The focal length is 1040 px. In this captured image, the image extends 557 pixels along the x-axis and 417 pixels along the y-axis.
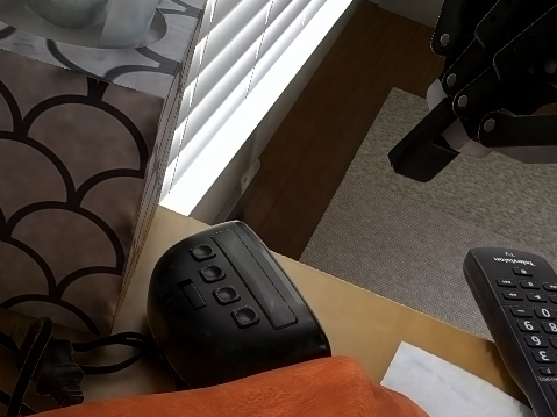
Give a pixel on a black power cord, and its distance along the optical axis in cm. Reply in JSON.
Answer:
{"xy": [56, 358], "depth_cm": 42.9}

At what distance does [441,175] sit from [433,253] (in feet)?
0.953

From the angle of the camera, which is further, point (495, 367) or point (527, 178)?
point (527, 178)

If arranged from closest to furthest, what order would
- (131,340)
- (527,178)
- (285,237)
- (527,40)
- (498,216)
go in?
(527,40) → (131,340) → (285,237) → (498,216) → (527,178)

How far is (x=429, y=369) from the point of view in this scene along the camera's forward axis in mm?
515

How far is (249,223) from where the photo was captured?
1.914 meters

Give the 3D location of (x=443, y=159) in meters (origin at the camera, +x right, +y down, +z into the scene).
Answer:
(0.069, -0.020, 0.436)

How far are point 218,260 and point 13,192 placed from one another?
0.097m

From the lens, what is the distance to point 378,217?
2023 millimetres

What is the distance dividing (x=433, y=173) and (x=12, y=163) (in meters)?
0.175

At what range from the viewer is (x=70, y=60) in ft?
1.328

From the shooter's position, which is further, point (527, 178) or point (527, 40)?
point (527, 178)

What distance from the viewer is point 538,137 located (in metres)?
0.375

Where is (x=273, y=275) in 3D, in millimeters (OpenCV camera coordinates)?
(-2, 30, 470)

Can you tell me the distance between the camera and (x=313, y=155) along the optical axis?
2.164 meters

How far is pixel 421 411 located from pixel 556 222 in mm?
1808

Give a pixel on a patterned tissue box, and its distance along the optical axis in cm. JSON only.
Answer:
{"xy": [56, 228], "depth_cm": 44.3}

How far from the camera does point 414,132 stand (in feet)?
1.408

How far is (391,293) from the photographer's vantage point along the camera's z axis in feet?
6.039
